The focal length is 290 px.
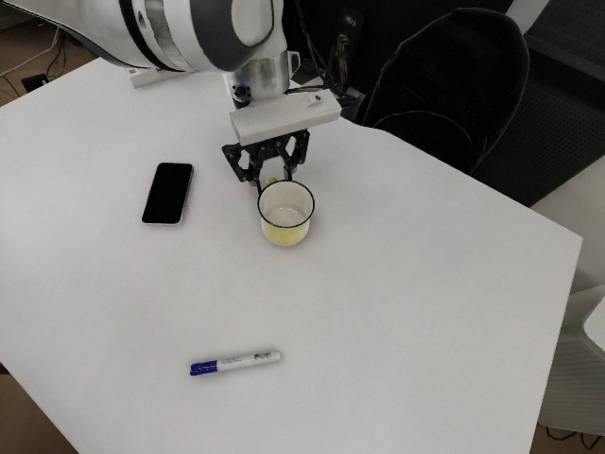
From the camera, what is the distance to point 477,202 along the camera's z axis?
0.62m

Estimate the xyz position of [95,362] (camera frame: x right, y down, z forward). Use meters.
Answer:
(-0.307, 0.202, 0.428)

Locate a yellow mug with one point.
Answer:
(283, 216)

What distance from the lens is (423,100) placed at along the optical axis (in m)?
0.68

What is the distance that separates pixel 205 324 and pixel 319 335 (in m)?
0.18

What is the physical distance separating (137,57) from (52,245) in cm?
41.2

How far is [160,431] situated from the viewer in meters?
0.40

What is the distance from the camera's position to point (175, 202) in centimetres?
55.5

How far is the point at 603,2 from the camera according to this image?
0.55m

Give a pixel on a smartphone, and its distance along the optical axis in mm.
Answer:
[170,178], 582 mm

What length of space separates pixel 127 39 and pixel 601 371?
1.19 meters

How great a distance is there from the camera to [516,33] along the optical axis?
0.57 m

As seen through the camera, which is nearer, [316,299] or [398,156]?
[316,299]

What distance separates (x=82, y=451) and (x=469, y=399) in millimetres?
549

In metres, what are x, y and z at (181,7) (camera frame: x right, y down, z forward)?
(-0.095, -0.172, 0.226)

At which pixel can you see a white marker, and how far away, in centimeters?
(274, 355), 43.6 centimeters

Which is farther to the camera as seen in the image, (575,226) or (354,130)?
(575,226)

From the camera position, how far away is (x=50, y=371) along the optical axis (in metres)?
0.42

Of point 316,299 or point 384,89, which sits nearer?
point 316,299

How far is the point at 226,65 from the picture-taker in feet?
0.88
